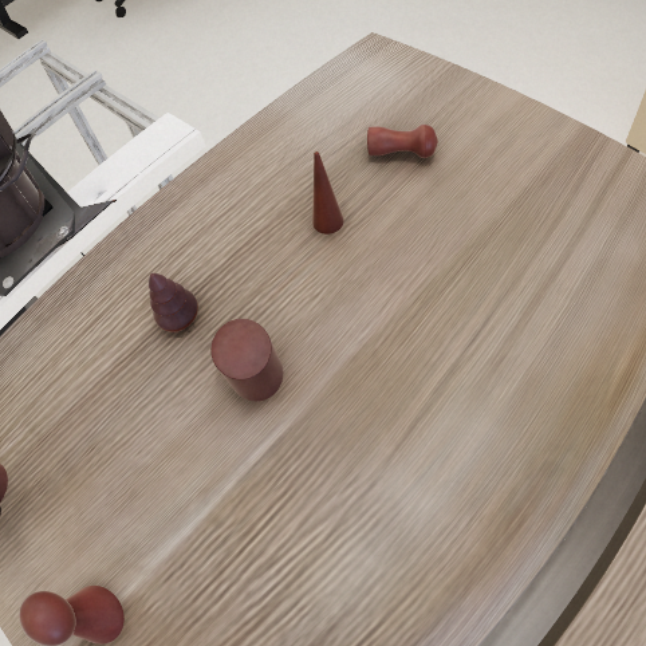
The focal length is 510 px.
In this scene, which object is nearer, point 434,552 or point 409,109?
point 434,552

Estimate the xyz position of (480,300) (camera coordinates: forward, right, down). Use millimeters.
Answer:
(343, 109, -14)

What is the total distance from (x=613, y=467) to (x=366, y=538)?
6.14 inches

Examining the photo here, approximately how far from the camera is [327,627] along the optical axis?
0.851 ft

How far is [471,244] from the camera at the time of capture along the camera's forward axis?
1.197 ft

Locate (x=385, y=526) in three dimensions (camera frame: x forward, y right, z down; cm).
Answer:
(28.4, 3.6, 11.9)

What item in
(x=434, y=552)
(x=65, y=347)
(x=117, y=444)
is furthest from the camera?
(x=65, y=347)

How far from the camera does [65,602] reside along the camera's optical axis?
225 millimetres

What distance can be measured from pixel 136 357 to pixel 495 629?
293mm

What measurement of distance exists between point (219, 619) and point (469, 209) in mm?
336

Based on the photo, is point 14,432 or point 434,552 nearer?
point 434,552

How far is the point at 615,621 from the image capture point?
13.8 cm

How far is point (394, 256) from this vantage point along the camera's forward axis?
36.7 centimetres

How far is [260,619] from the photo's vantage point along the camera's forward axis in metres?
0.27

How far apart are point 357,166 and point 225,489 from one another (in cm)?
27.2

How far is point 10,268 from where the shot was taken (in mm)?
412

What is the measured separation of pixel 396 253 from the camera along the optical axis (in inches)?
14.50

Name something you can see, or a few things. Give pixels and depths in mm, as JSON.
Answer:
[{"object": "dark red cylinder", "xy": [259, 365], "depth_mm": 296}, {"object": "slender reddish-brown cone", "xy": [329, 215], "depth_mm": 367}]
